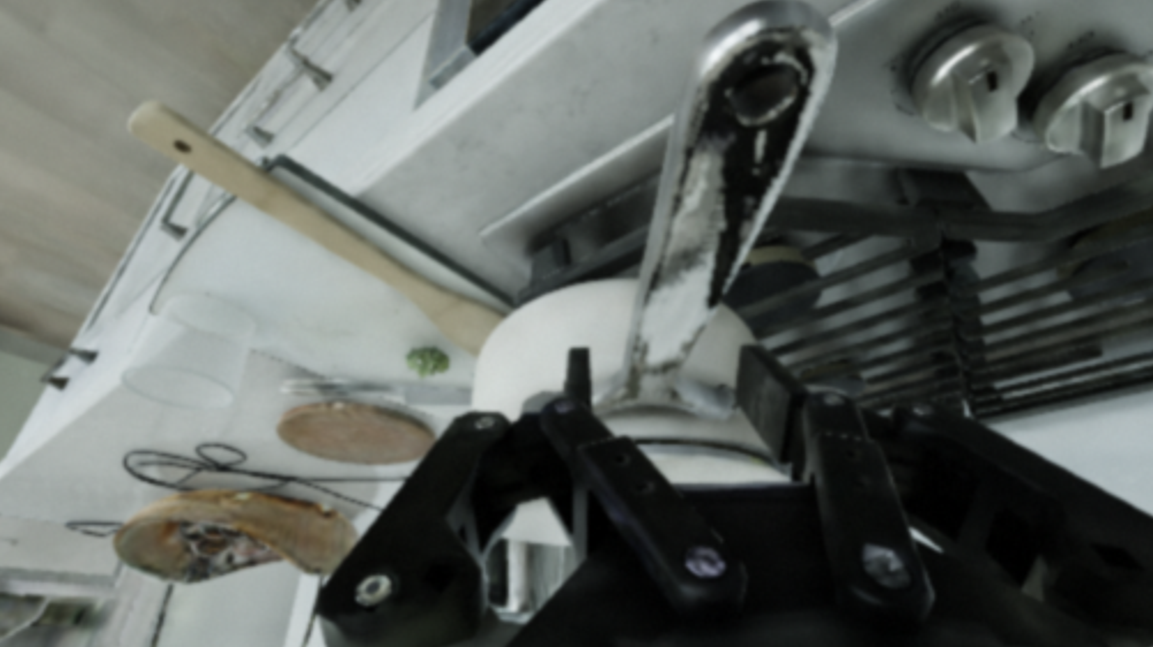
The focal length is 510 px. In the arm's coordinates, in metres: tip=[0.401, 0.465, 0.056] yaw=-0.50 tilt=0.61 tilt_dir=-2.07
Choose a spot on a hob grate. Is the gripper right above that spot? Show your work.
Hob grate: at (963, 288)
Going straight down, the gripper lands at: (660, 355)
Error right in the image ≈ 0.235 m
Error up in the image ≈ -0.119 m, after correcting for the viewing angle (in raw pixels, the point is above the landing spot)
Image right, in the arm's axes = (cos(yaw), sin(yaw)) = (cos(-0.50), sin(-0.50)) = (0.878, -0.479)
Image up, in the arm's axes = (-sin(yaw), cos(yaw)) = (0.479, 0.878)
Move = error right · image right + error up · image up = 0.235 · (0.878, -0.479) + (-0.119) · (0.479, 0.878) = (0.149, -0.217) m
Goal = tip + move = (0.401, 0.465) + (0.149, -0.217) = (0.550, 0.248) m
Length of the move = √(0.149² + (-0.217)²) = 0.263 m
Lined up (within 0.02 m)? 0.263 ≥ 0.02, so no
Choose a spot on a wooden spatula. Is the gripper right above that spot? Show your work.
Wooden spatula: at (479, 323)
Going straight down, the gripper lands at: (660, 355)
Error right in the image ≈ -0.100 m
Error up in the image ≈ -0.186 m, after correcting for the viewing angle (in raw pixels, the point is above the landing spot)
Image right, in the arm's axes = (cos(yaw), sin(yaw)) = (cos(-0.50), sin(-0.50)) = (0.878, -0.479)
Image up, in the arm's axes = (-sin(yaw), cos(yaw)) = (0.479, 0.878)
Move = error right · image right + error up · image up = -0.100 · (0.878, -0.479) + (-0.186) · (0.479, 0.878) = (-0.177, -0.115) m
Goal = tip + move = (0.401, 0.465) + (-0.177, -0.115) = (0.224, 0.350) m
Length of the move = √((-0.177)² + (-0.115)²) = 0.211 m
Lined up (within 0.02 m)? 0.211 ≥ 0.02, so no
